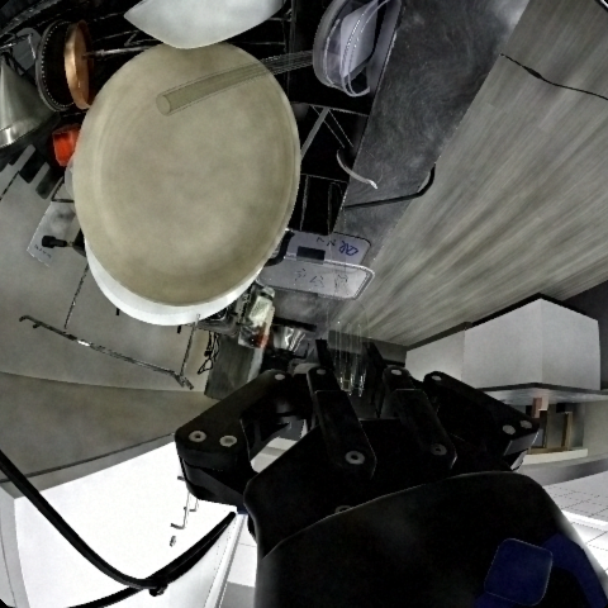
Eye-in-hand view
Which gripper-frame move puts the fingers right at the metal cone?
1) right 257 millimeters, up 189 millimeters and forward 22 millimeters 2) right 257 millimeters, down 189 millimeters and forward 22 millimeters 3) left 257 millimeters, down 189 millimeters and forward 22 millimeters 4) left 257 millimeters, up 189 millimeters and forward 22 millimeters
4
